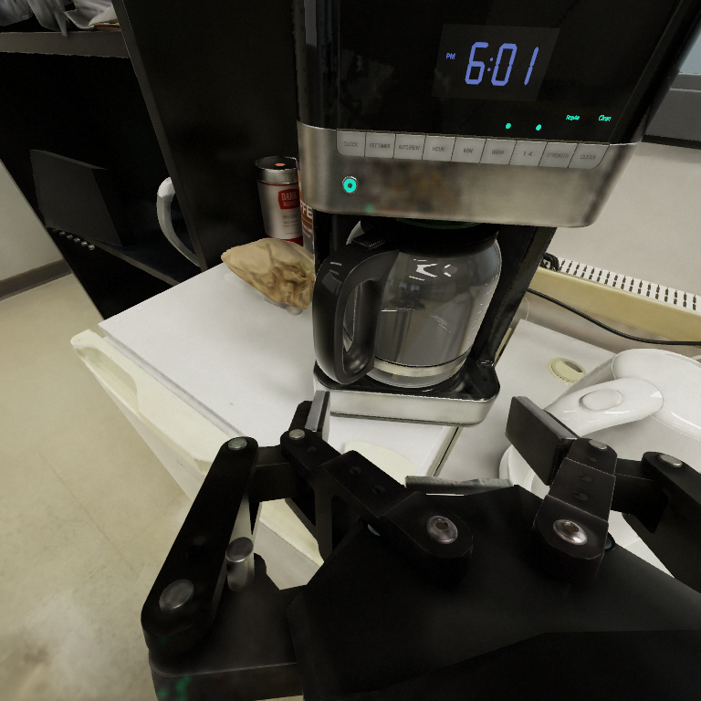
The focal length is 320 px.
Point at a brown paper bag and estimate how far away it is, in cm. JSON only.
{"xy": [289, 279], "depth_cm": 47.8}
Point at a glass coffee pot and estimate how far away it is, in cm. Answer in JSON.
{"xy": [413, 306], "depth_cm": 25.7}
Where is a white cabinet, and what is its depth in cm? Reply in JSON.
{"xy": [153, 397], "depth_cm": 37.8}
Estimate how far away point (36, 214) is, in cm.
101.9
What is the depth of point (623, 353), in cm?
31.4
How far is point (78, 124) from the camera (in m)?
1.033
